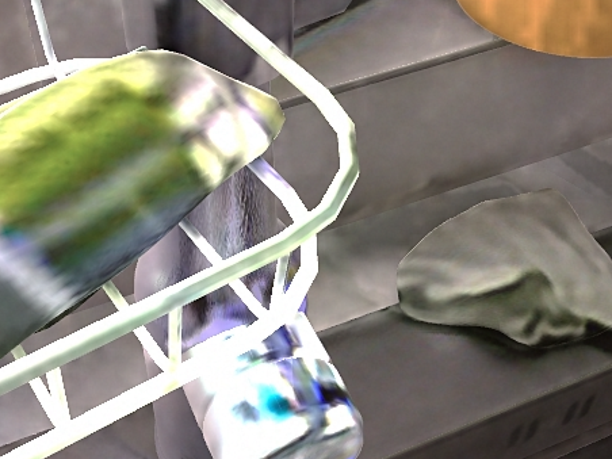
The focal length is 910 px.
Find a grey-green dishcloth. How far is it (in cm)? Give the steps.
Position in the image: (465, 275)
Opposite edges: (398, 299), (607, 254)
Size in the image = sqrt((607 - 398)^2 + (299 - 254)^2) = 214 px
True size ≈ 9.9 cm
Depth = focal length * true size / size in the image = 910 * 9.9 / 214 = 42.1 cm
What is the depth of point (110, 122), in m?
0.163
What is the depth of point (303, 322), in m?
0.280
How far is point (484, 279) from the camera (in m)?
0.390
